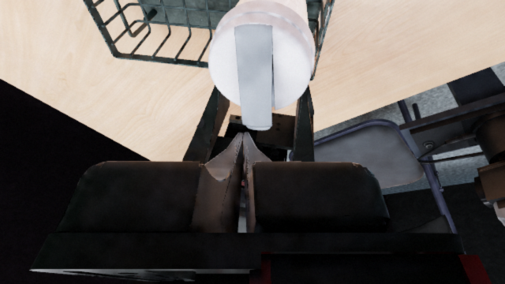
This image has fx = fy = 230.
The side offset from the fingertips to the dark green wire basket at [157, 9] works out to 117 mm left.
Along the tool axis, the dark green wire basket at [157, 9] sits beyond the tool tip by 218 mm.
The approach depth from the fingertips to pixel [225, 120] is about 213 mm.
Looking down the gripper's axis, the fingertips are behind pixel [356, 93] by 179 mm.
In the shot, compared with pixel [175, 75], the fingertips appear lower.
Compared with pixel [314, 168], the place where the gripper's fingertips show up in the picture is higher.
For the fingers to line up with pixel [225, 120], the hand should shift 51 mm left.
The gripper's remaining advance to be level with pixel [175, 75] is 234 mm.
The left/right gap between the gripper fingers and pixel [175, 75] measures 130 mm left.
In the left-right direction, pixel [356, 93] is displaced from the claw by 173 mm right.
